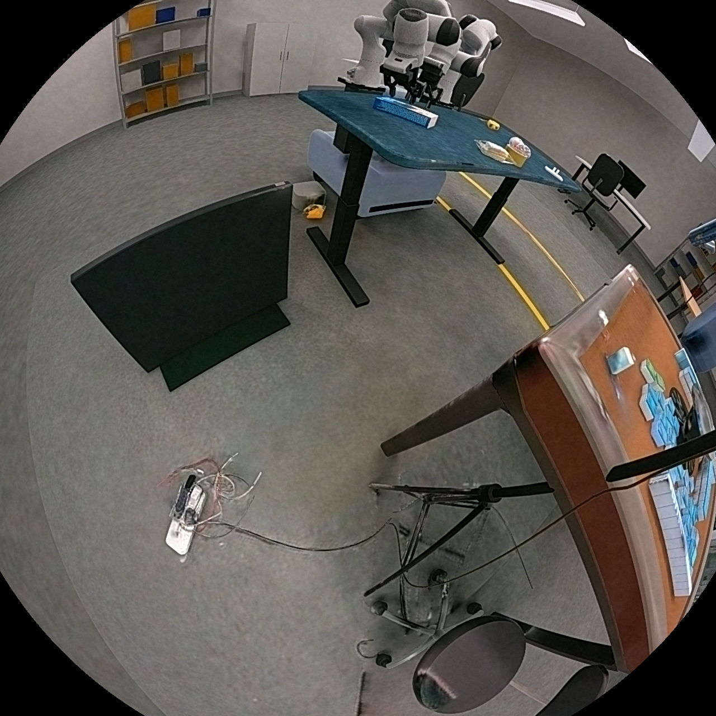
How far back from the lens is the spot at column 419, row 309?

53.0 in.

Tell me how far into the scene the mahjong tiles at pixel column 655, row 487 sits, measured from the camera.

10.7 in.

Could you figure out which of the spot at column 238, row 501 and the screen at pixel column 142, row 287 is farther away?

The spot at column 238, row 501.

How far away from the viewer does the cookie box at pixel column 414, row 117 sit?

28.1 in.

The spot at column 93, row 425 or the spot at column 436, row 211, farther from camera?

The spot at column 436, row 211.

Order the spot at column 445, row 441 and the spot at column 516, row 335 by distance to the camera: which is closest?

The spot at column 445, row 441.

